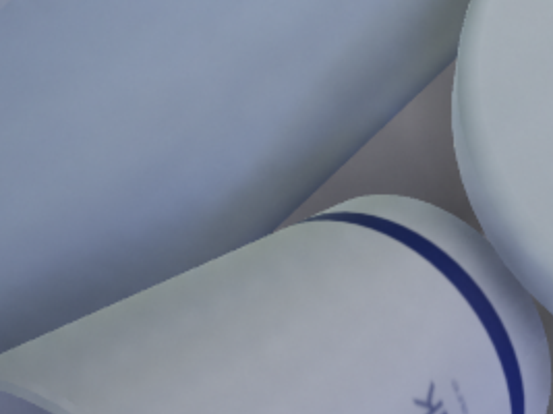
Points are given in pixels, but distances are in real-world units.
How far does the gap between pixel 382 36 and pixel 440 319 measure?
6.7 cm

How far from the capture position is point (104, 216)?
0.229m

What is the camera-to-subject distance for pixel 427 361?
0.702 feet

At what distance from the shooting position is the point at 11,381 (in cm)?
18.0

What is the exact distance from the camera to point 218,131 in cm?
24.0

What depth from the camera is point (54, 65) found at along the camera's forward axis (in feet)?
0.608

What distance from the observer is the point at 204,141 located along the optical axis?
0.782ft

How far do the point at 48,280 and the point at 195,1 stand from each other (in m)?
0.054

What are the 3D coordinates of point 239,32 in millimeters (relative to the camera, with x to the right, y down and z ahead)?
(-6, -26, 219)

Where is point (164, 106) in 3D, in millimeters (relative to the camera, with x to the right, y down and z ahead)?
(-16, -15, 218)

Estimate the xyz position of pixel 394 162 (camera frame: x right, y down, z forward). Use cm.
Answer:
(2.4, -0.9, 29.8)

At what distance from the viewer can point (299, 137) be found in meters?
0.271

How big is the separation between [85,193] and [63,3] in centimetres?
4.7

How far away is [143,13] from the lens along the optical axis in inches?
7.61

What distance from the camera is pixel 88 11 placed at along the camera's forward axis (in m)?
0.182
